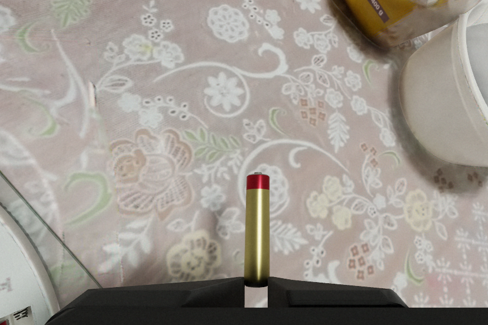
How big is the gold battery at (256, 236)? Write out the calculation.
Actual span ≈ 4.3 cm
Opposite edges: (256, 172), (256, 287)
Apparent span = 287 − 172 = 115 px
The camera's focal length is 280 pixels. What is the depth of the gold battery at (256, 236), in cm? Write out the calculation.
Depth = focal length × actual span / apparent span = 280 × 4.3 / 115 = 10.5 cm
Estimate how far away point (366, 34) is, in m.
0.310
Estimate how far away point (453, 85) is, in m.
0.239
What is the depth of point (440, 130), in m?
0.263
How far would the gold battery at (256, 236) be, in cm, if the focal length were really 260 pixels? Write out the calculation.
Depth = focal length × actual span / apparent span = 260 × 4.3 / 115 = 9.7 cm
